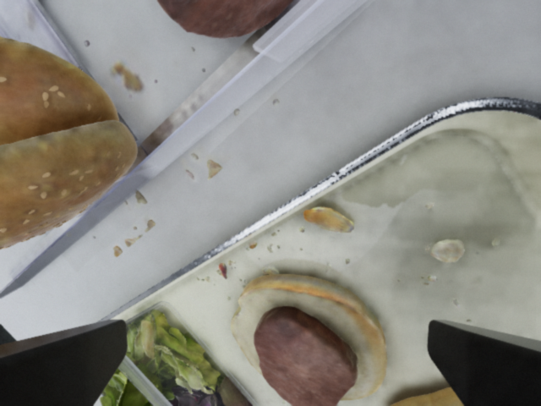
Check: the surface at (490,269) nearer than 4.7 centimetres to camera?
no
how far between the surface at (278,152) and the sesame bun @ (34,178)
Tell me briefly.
Around 9.3 centimetres.
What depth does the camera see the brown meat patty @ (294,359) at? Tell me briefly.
Looks like 13.5 centimetres.
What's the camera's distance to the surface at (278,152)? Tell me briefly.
Roughly 12.3 centimetres from the viewpoint.
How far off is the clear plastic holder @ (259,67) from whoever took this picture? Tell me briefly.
That's 8.7 centimetres.
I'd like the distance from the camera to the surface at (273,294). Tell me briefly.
Around 13.7 centimetres.
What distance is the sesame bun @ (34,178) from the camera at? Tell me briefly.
It's about 8.2 centimetres away.
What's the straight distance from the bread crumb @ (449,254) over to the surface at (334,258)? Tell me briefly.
Estimated: 5.1 centimetres.
